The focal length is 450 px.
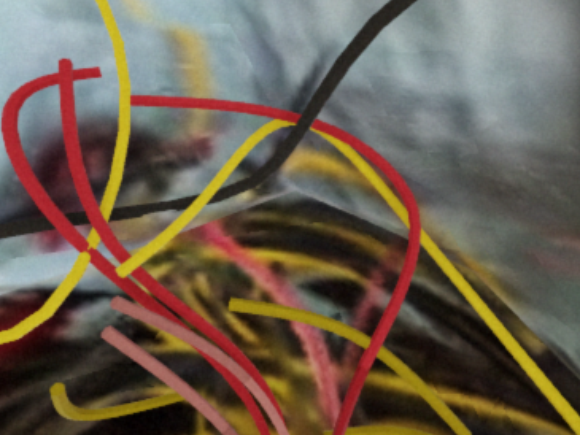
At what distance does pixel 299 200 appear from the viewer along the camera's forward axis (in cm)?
12.5

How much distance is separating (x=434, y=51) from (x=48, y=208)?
0.07 meters

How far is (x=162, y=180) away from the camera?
10.3 cm

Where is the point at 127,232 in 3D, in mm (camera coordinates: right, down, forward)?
(-32, 3, 101)

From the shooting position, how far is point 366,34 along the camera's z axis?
70 millimetres

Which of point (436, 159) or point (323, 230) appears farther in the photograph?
point (323, 230)

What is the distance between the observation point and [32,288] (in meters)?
0.13

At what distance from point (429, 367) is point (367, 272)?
3.4 centimetres

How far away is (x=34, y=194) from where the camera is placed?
3.43 inches

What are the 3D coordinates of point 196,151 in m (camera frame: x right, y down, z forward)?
(-0.020, -0.015, 0.107)

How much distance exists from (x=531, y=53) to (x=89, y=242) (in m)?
0.08

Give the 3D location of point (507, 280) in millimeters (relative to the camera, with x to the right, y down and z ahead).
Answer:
(48, 14, 96)

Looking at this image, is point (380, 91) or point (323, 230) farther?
point (323, 230)

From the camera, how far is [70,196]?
0.10 meters

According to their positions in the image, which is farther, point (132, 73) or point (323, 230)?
point (323, 230)

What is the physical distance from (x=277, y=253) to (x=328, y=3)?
0.07 m

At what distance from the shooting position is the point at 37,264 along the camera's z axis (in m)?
0.10

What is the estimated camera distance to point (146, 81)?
0.11m

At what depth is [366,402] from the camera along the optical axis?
0.441ft

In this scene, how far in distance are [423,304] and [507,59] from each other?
0.254 ft
